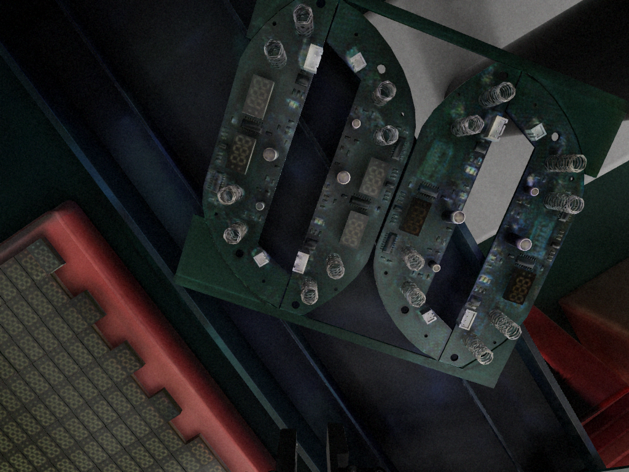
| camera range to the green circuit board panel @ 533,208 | 8 in. |
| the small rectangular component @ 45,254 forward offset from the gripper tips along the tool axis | 2 in. |
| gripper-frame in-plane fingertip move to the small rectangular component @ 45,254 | Left: 6 in and up: 3 in. |
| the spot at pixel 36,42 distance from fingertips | 10 in. |
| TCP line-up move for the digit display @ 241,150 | Left: 1 in and up: 5 in. |
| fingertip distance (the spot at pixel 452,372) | 4 in. |
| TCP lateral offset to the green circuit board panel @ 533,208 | Right: 5 in. |
